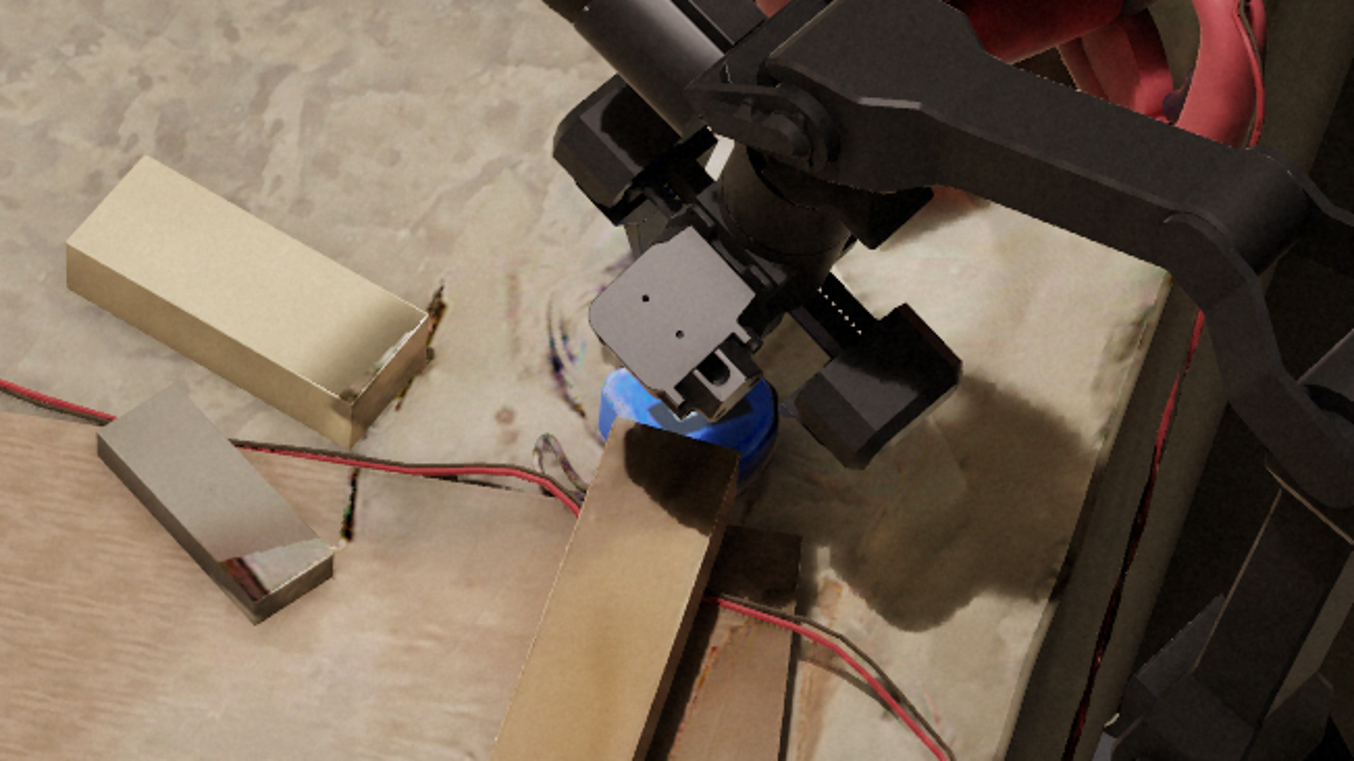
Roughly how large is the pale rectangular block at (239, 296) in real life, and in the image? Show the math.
True size ≈ 15.6 cm
Edge pixels: (92, 212), (401, 389)
Size in the image = √((401 - 92)² + (389 - 212)²) = 356 px
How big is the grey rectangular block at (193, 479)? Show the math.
True size ≈ 11.2 cm
Edge pixels: (129, 410), (300, 596)
Size in the image = √((300 - 129)² + (596 - 410)²) = 253 px
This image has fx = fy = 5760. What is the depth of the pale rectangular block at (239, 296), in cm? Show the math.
Depth = focal length × true size / size in the image = 5760 × 15.6 / 356 = 252.4 cm
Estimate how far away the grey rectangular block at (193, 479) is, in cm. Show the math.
Depth = focal length × true size / size in the image = 5760 × 11.2 / 253 = 255.0 cm
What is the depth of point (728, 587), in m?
2.421
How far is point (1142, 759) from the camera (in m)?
2.269
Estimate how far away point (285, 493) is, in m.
2.435
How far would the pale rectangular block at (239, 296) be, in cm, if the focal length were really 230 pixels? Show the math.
Depth = focal length × true size / size in the image = 230 × 15.6 / 356 = 10.1 cm
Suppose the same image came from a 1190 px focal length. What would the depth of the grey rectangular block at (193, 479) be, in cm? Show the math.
Depth = focal length × true size / size in the image = 1190 × 11.2 / 253 = 52.7 cm
